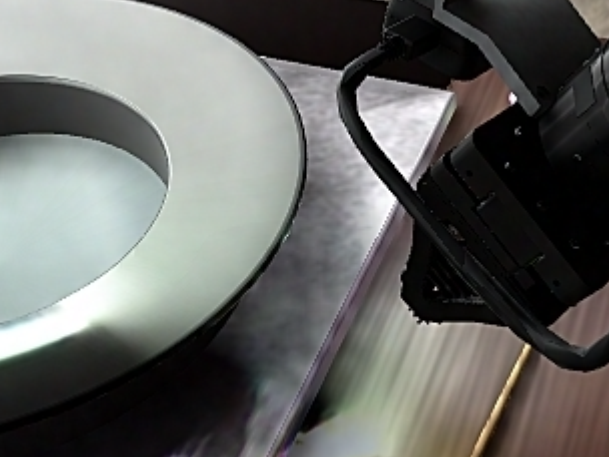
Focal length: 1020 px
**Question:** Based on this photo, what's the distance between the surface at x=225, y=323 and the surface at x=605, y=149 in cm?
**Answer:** around 34.6 centimeters

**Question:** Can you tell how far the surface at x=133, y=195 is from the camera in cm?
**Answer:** around 71.8 centimeters

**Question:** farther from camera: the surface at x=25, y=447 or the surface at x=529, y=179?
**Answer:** the surface at x=25, y=447

